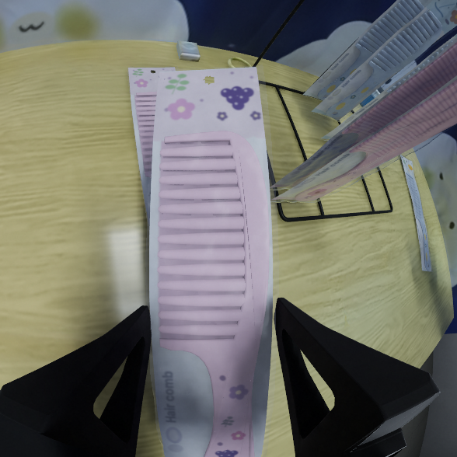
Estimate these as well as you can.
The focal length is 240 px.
To line up with the small silver block, the gripper must shift left.
Expressed in the hand's own frame, the displacement to the blue comb near <404, 57> is 219 mm right, 189 mm up and 141 mm forward.
The gripper's vertical error to the small silver block, expressed in its own frame, is 188 mm up.
